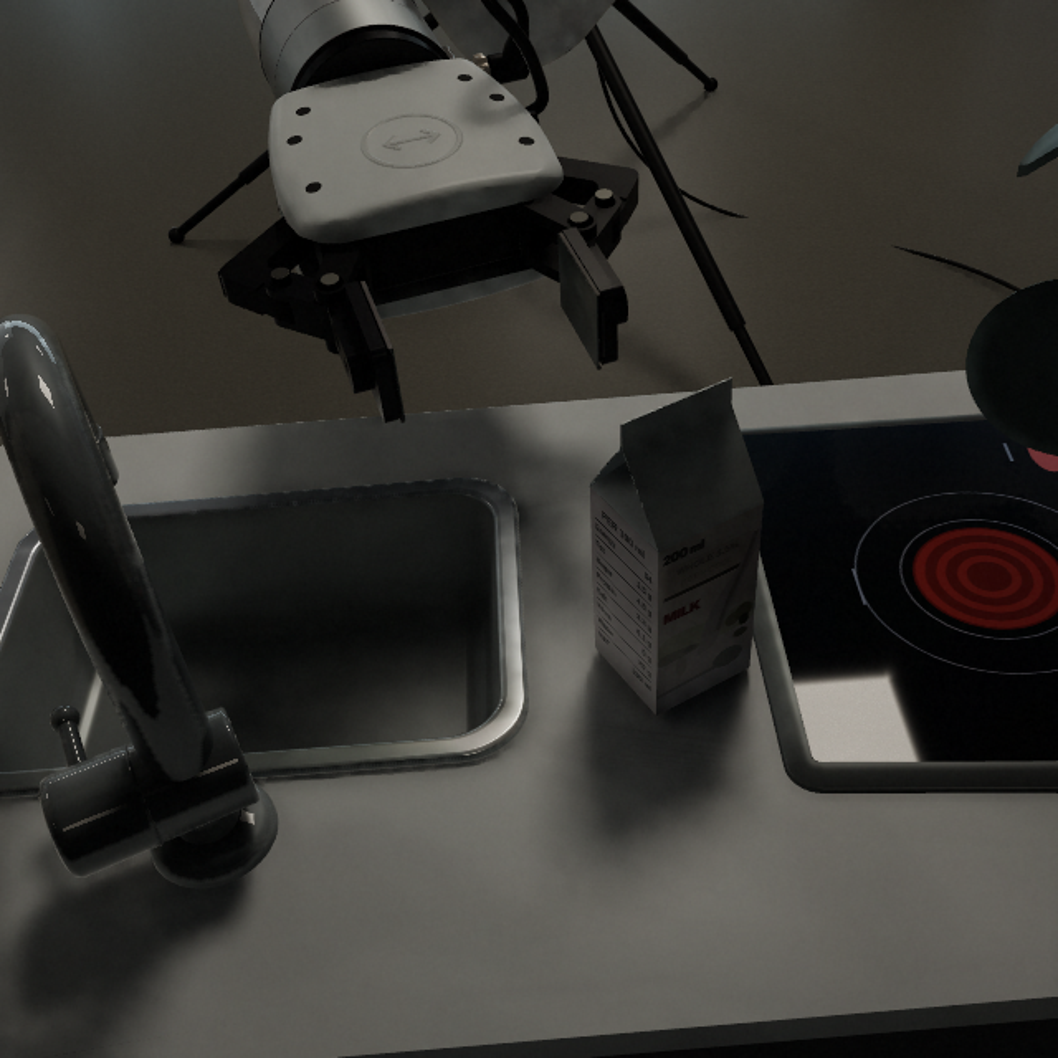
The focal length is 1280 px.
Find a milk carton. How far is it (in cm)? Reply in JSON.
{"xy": [690, 457], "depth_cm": 36.5}
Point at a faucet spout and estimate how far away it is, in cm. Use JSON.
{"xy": [81, 546], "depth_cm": 30.9}
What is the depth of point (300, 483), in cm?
51.3
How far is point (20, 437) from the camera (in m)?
0.312
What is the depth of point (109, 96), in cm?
211.6
